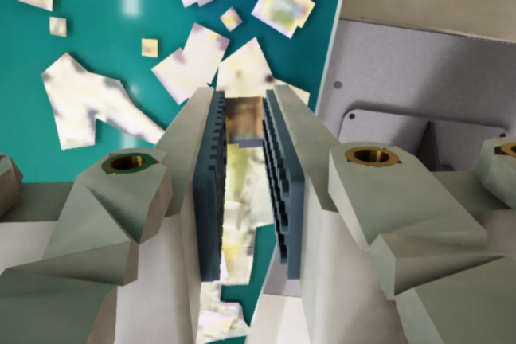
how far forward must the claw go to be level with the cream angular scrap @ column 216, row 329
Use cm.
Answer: It's 1.5 centimetres.
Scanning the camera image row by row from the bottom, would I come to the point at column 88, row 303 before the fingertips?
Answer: Yes.
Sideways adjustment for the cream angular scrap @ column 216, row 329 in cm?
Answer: Close to 1.0 centimetres left.
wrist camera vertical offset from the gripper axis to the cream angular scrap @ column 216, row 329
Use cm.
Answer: I'd say 9.1 centimetres down.
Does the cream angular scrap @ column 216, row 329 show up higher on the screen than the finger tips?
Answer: No.
